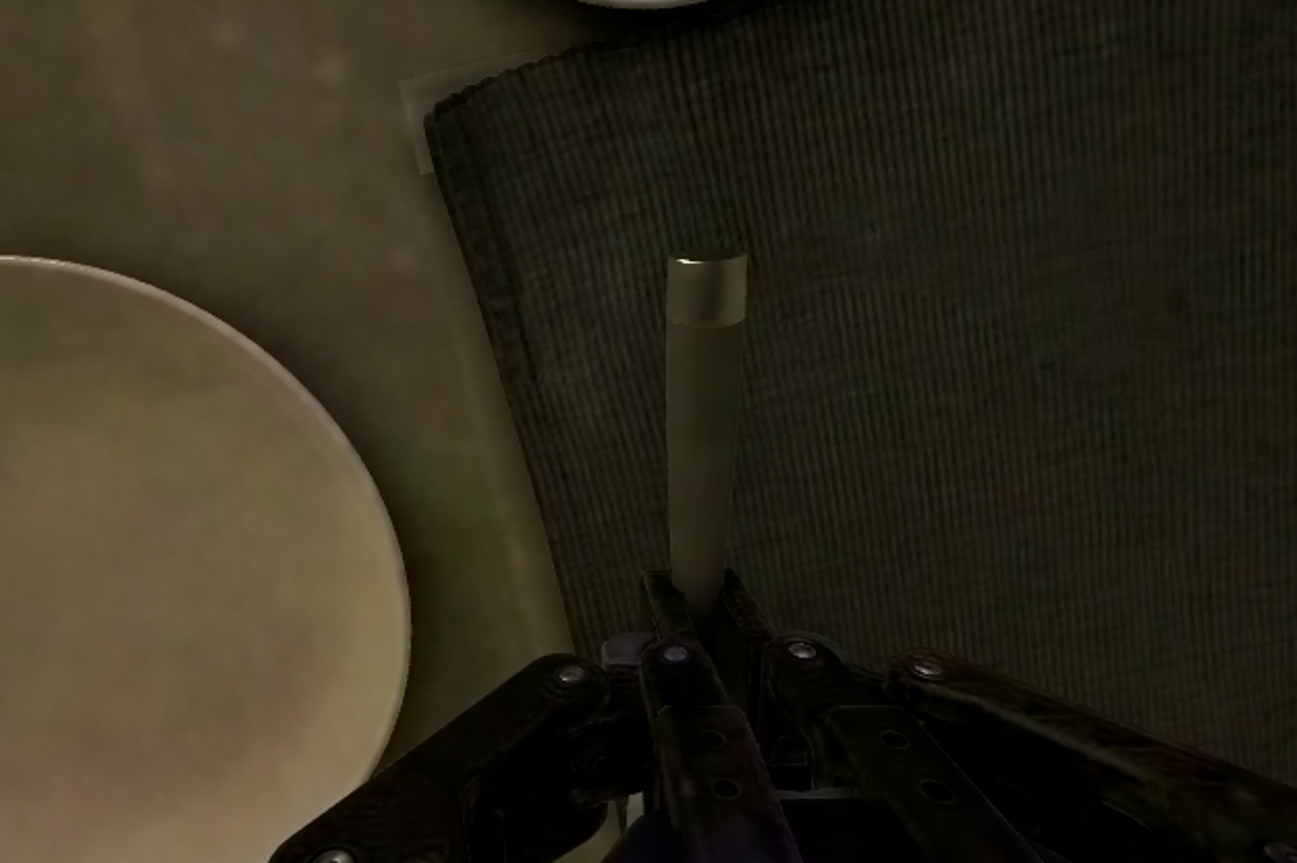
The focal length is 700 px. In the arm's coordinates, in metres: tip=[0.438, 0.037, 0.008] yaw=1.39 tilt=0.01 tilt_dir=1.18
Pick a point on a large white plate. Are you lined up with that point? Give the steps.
Large white plate: pixel (152, 513)
Where the gripper would land: (653, 534)
Gap right in the picture ≈ -0.147 m
Gap up in the picture ≈ 0.011 m
Picture right, in the arm's axes = (cos(yaw), sin(yaw)) = (cos(1.39), sin(1.39)) = (0.180, 0.984)
Picture up, in the arm's axes = (-sin(yaw), cos(yaw)) = (-0.984, 0.180)
Move = gap right × picture right + gap up × picture up = -0.147 × (0.180, 0.984) + 0.011 × (-0.984, 0.180) = (-0.037, -0.143) m
New position = tip + move = (0.438, 0.037) + (-0.037, -0.143) = (0.401, -0.106) m
Length of the move = √((-0.037)² + (-0.143)²) = 0.148 m
Lined up (within 0.02 m)? 0.148 ≥ 0.02, so no
